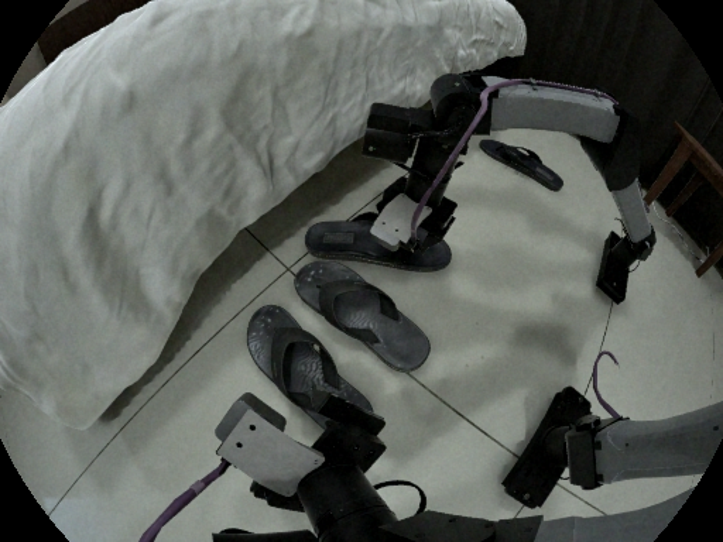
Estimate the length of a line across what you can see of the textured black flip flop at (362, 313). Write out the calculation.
True size ≈ 8.9 cm
Opposite edges: (347, 335), (381, 289)
Size in pixels = √((381 - 347)² + (335 - 289)²) = 57 px
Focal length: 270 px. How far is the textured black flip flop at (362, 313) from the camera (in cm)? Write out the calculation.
Depth = focal length · true size / size in pixels = 270 · 8.9 / 57 = 42.2 cm
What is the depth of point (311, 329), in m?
0.45
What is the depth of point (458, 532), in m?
0.08
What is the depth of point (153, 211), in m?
0.24
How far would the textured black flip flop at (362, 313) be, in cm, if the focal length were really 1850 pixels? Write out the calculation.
Depth = focal length · true size / size in pixels = 1850 · 8.9 / 57 = 288.9 cm
